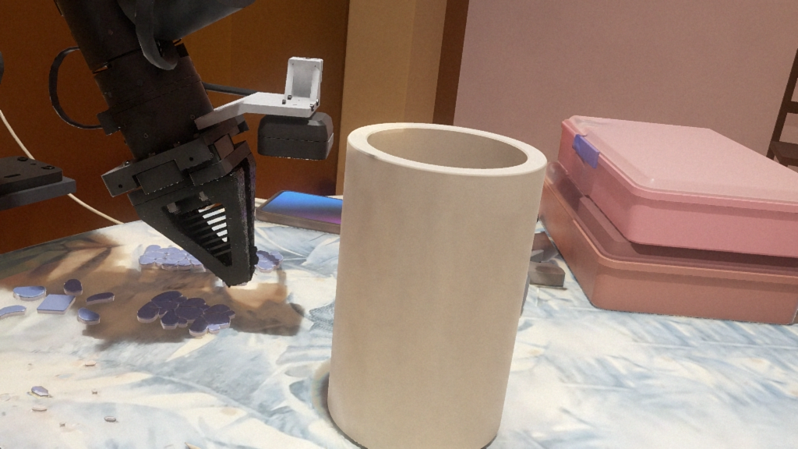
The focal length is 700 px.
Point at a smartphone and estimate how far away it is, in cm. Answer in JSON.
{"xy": [284, 203], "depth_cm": 69.5}
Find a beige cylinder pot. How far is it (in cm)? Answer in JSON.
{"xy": [454, 314], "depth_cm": 33.4}
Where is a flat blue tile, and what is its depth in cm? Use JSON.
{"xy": [24, 294], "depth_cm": 48.1}
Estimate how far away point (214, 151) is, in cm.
40.2
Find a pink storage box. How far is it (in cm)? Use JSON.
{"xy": [666, 164], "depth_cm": 57.9}
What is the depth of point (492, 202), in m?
0.318
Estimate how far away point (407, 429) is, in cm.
35.6
